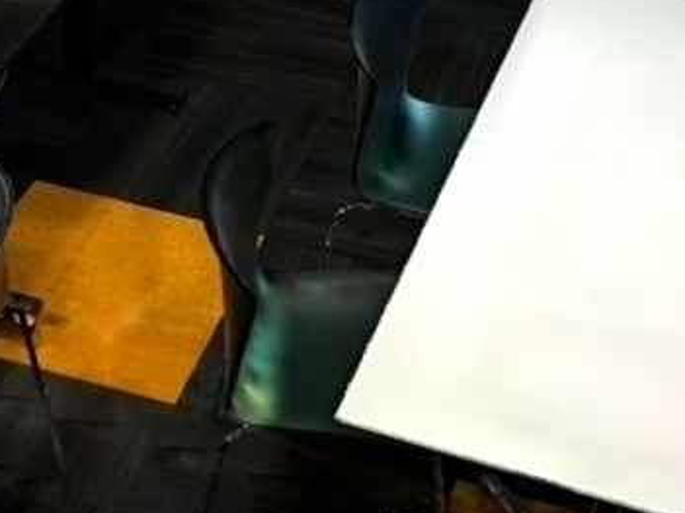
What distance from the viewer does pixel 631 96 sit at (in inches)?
110.51

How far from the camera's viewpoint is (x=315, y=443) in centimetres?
304.0

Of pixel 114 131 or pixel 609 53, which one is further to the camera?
pixel 114 131

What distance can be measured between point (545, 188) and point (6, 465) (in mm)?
1220

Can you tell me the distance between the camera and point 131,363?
10.414 ft

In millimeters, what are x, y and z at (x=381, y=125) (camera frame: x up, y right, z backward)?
(278, 83, -3080)

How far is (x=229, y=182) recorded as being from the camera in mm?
2435

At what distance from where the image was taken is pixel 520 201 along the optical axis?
2.51 m

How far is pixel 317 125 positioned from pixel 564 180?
148.4cm

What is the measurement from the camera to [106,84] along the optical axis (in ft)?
12.86

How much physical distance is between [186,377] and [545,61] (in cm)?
102.5

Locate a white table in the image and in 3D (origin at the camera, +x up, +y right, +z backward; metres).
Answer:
[615,279], at (-0.037, 0.441, -2.362)

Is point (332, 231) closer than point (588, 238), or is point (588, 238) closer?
point (588, 238)

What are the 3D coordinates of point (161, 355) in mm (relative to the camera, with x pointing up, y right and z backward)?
(-219, -400, -3201)

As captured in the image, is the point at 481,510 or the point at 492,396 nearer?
the point at 492,396

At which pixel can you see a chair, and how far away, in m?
[309, 355], 2.638 m

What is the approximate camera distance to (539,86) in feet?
9.22

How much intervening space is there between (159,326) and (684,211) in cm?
127.6

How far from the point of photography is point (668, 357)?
2225 millimetres
